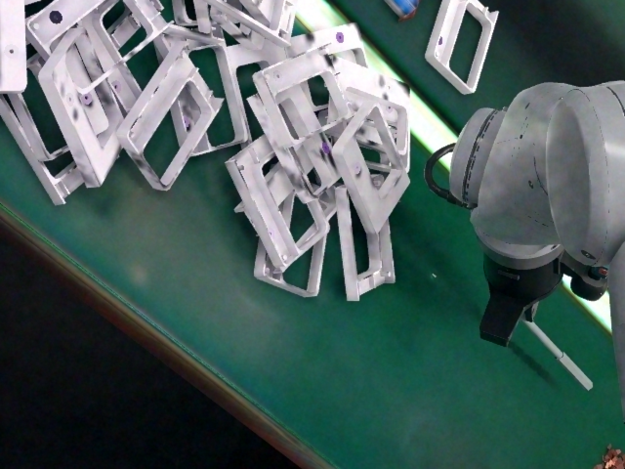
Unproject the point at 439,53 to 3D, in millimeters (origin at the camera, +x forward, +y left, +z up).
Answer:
(1477, -117, 167)

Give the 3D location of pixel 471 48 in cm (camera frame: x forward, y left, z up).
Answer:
(151.4, -15.0, 17.6)

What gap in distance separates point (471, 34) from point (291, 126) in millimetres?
283

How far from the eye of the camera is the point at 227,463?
2.23m

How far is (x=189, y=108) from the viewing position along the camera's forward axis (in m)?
1.25

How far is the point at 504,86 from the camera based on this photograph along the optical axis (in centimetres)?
154.5

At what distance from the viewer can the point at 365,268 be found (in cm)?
137.5

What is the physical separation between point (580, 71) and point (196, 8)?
53.8 cm

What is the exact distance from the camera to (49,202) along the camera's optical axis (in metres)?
1.14

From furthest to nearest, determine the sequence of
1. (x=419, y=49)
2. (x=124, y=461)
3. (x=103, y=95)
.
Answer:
1. (x=124, y=461)
2. (x=419, y=49)
3. (x=103, y=95)

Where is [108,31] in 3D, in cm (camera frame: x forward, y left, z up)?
(119.0, 15.1, 15.0)

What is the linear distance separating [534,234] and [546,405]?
472mm

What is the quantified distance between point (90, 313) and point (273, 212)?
87.5cm

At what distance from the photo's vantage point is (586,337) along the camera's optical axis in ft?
5.24

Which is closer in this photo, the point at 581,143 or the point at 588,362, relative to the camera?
the point at 581,143

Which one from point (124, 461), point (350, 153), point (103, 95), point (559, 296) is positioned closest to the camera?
point (103, 95)

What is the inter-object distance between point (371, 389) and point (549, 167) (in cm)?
48.3

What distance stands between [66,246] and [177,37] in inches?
7.85

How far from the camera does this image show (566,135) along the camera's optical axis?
0.88 metres

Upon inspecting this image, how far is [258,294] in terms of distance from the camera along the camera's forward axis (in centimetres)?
128.2

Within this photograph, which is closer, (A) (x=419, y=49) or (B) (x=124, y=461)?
(A) (x=419, y=49)

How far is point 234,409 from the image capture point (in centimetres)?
127.3

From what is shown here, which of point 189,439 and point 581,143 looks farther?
point 189,439
